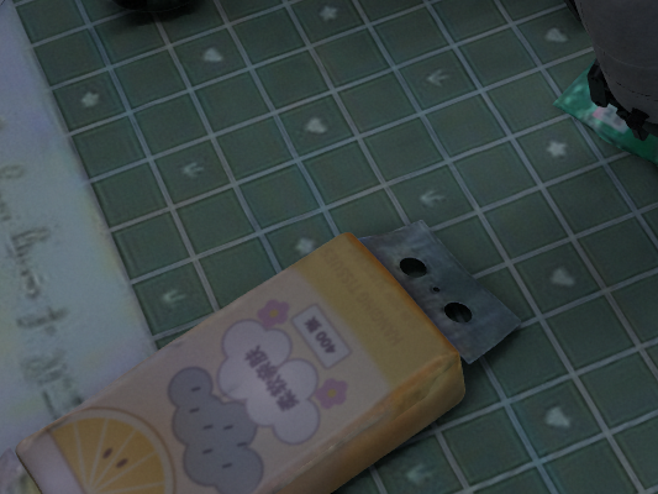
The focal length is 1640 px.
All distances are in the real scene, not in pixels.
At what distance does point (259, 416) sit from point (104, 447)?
3.83 inches

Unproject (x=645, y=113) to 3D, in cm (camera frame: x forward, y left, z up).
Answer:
(96.7, -18.6, 7.9)

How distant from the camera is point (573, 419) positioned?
3.497ft

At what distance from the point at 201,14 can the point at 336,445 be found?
42.5 cm

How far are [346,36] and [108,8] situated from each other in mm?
192

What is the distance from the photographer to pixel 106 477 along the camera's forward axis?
1.003 meters

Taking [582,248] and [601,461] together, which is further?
[582,248]

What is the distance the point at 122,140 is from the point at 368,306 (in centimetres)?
27.0

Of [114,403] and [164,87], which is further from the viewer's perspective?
[164,87]

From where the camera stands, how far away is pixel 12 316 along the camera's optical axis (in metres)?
1.142

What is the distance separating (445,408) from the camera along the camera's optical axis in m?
1.062

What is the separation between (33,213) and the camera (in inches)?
46.85

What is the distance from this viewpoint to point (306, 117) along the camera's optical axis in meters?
1.221

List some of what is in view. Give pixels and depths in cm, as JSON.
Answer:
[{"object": "orange pack", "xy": [293, 358], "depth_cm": 103.9}]

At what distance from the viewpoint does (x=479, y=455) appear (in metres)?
1.057

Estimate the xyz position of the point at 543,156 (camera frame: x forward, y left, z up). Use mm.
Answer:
(1186, -155, 66)

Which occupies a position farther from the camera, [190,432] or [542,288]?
[542,288]

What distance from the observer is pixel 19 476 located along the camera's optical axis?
40.14 inches
